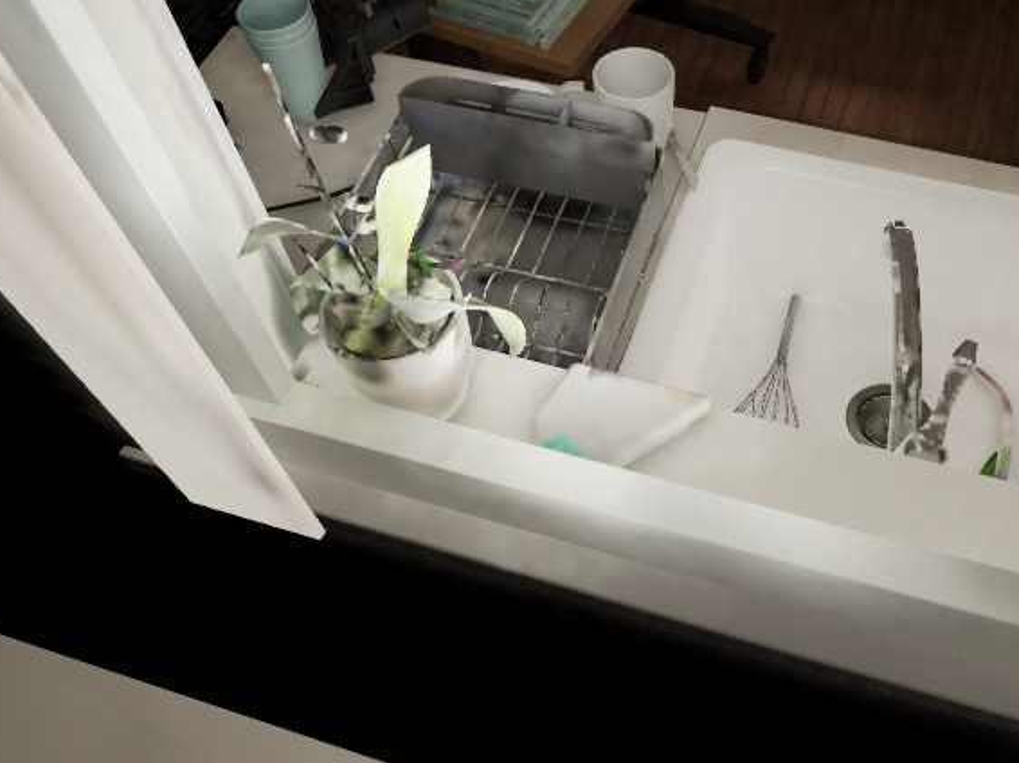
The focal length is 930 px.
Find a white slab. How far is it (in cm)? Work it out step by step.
Position in the image: (566, 425)
Edge pixels: (545, 401), (676, 435)
Size in pixels = √((676 - 545)² + (435 - 401)²) = 135 px
True size ≈ 9.8 cm
Distance from the camera = focal length · true size / size in pixels = 930 · 9.8 / 135 = 67.5 cm
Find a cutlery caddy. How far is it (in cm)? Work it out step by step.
Position in the image: (577, 157)
Edge pixels: (401, 114), (655, 164)
Size in pixels = √((655 - 401)² + (164 - 114)²) = 259 px
True size ≈ 29.9 cm
Distance from the camera = focal length · true size / size in pixels = 930 · 29.9 / 259 = 107.4 cm
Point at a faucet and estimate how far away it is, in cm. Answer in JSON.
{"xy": [937, 450], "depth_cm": 81.0}
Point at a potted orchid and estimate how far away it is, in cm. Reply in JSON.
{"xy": [414, 303], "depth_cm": 53.1}
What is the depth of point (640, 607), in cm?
61.4
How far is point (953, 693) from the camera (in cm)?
58.1
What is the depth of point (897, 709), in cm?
65.6
